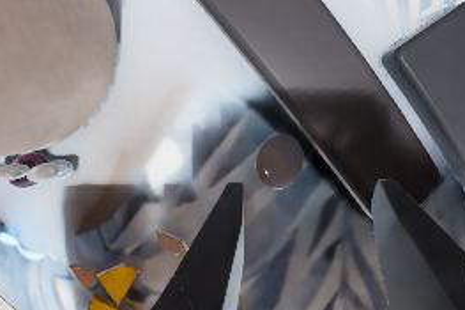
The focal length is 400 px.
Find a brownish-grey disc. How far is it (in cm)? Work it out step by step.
Location: (271, 156)
Endpoints: (260, 180), (298, 141)
Size in pixels = sqrt((298 - 260)**2 + (180 - 141)**2) = 54 px
Physical size ~ 2.1 cm
Depth = focal length * physical size / size in pixels = 400 * 2.1 / 54 = 15.6 cm
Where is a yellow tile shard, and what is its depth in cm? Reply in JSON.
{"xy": [115, 280], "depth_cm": 15.8}
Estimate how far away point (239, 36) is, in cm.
14.4
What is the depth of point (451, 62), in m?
0.141
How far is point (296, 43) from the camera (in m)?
0.144
